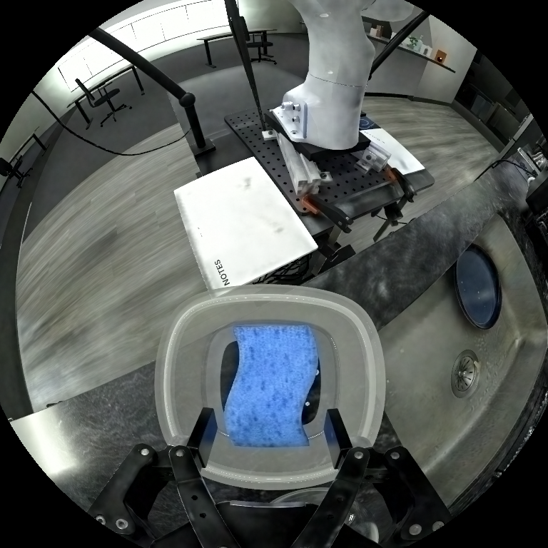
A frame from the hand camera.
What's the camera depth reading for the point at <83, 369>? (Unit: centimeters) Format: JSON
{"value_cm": 92}
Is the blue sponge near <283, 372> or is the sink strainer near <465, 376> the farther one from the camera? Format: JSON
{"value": "sink strainer"}
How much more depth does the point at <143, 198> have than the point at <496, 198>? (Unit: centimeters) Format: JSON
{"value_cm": 109}
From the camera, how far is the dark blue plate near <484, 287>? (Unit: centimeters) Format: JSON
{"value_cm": 33}
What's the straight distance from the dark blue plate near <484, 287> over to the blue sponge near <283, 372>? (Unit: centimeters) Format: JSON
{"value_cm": 55}
